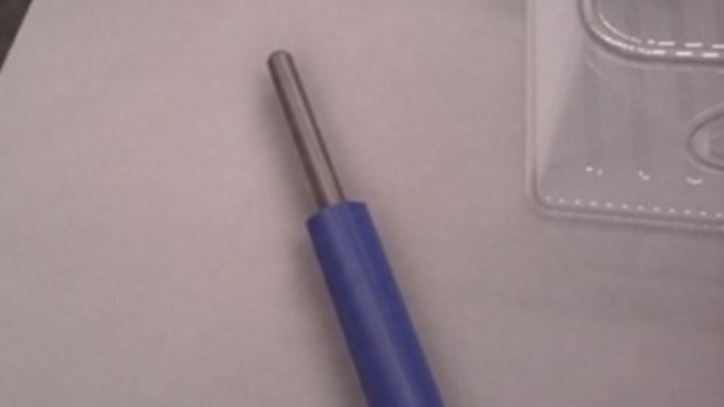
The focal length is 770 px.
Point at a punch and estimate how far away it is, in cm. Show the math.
Location: (373, 332)
Endpoints: (323, 276), (385, 252)
Size in the image = sqrt((385 - 323)^2 + (276 - 252)^2) = 66 px
Physical size: about 1.4 cm
Depth = focal length * physical size / size in the image = 770 * 1.4 / 66 = 16.3 cm
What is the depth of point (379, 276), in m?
0.158
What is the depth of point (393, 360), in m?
0.149
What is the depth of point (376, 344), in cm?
15.1
